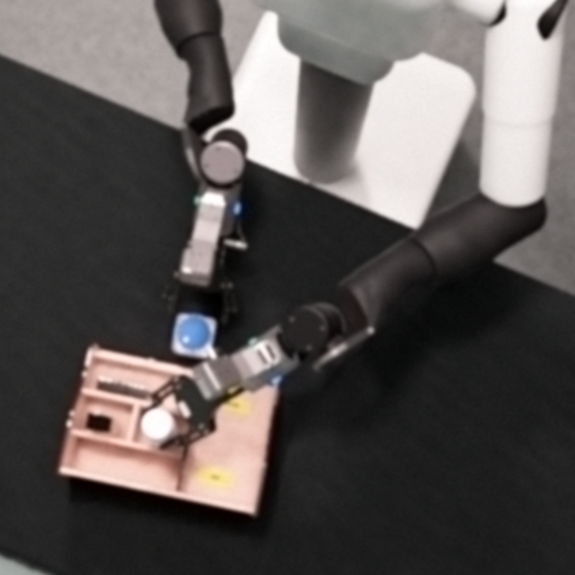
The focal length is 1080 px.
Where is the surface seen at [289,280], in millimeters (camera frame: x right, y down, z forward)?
(2, -12, 1676)

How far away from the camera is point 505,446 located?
165.3 cm

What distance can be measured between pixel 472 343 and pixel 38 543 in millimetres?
717

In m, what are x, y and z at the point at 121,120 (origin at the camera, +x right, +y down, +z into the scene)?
(-0.266, -0.268, 1.704)

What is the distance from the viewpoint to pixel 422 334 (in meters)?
1.675

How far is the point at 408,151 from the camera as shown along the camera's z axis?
2223 millimetres

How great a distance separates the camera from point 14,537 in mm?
1576

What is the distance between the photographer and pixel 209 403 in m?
1.401

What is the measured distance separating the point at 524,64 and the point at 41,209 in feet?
2.547

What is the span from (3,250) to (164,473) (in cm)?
43.0

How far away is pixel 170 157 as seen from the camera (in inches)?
66.86

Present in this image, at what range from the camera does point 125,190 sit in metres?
1.683

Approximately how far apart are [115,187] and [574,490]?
0.833m

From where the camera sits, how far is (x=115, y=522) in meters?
1.591

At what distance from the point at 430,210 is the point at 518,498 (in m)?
0.975

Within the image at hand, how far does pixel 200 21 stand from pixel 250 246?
363mm

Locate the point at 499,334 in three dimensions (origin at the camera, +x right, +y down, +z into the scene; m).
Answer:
(0.323, 0.071, 1.684)

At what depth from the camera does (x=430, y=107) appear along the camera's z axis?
224.0 centimetres
